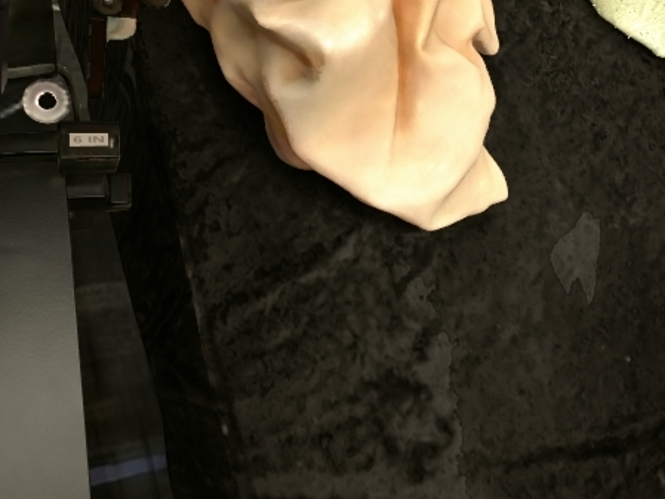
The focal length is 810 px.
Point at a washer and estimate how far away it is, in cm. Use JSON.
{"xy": [33, 92], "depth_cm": 38.6}
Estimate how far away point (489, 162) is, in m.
0.45
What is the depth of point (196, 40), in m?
0.44
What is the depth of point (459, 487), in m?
0.42
